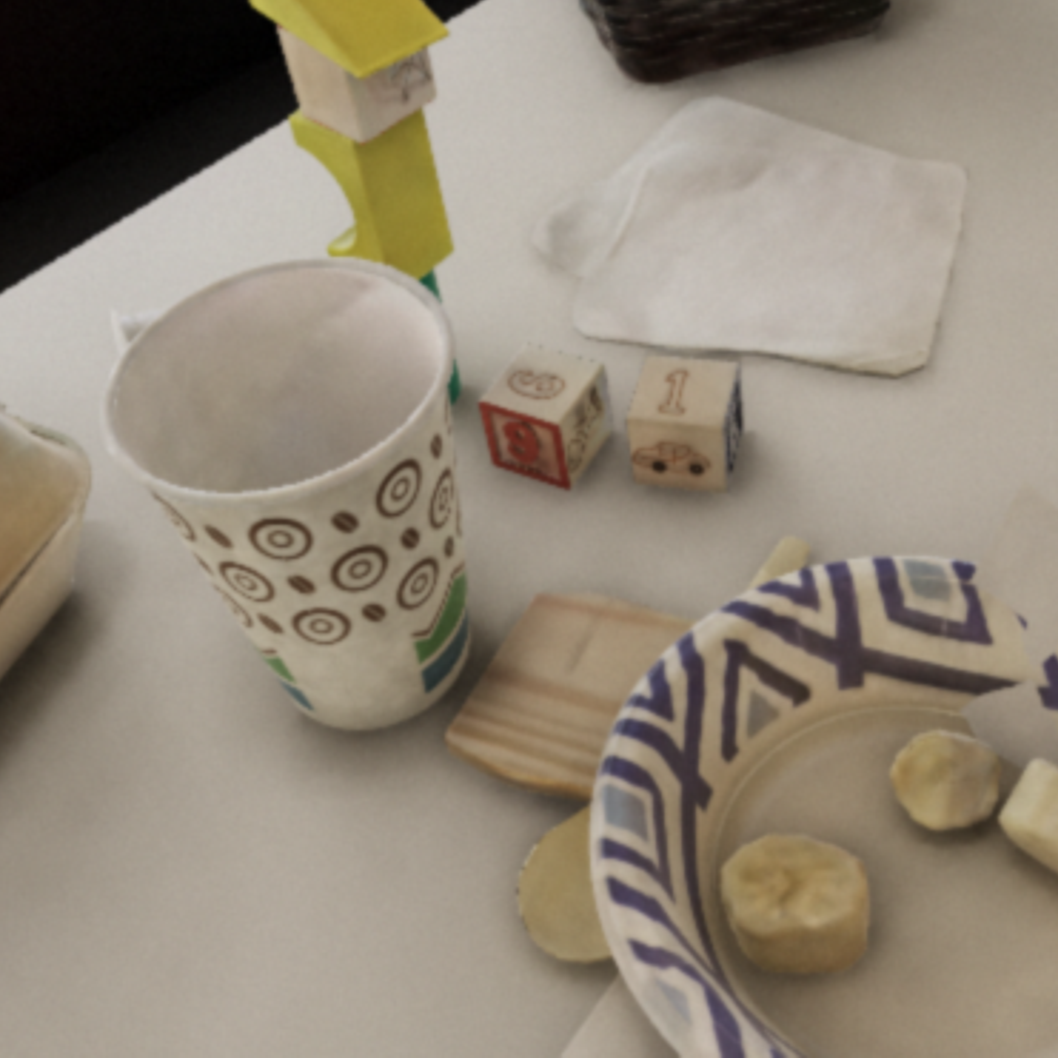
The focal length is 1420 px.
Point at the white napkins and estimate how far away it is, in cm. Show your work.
Position in the image: (720, 218)
Opposite edges: (616, 231), (949, 274)
Apparent size = √((949 − 616)² + (274 − 231)²) = 336 px
Real size ≈ 12.3 cm
Distance from the camera = focal length × real size ÷ apparent size = 1420 × 12.3 ÷ 336 = 52.0 cm
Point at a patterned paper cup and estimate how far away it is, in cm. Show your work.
Position in the image: (315, 380)
Opposite edges: (205, 285), (470, 640)
Apparent size = √((470 − 205)² + (640 − 285)²) = 443 px
Real size ≈ 12.5 cm
Distance from the camera = focal length × real size ÷ apparent size = 1420 × 12.5 ÷ 443 = 40.1 cm
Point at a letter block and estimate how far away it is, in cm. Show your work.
Position in the image: (571, 417)
Opposite edges: (525, 475), (566, 353)
Apparent size = √((566 − 525)² + (475 − 353)²) = 129 px
Real size ≈ 4.2 cm
Distance from the camera = focal length × real size ÷ apparent size = 1420 × 4.2 ÷ 129 = 46.2 cm
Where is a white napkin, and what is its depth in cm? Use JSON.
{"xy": [711, 118], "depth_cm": 59.7}
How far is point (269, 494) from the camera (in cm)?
31.6
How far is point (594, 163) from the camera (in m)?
0.591
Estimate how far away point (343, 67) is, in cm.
37.6
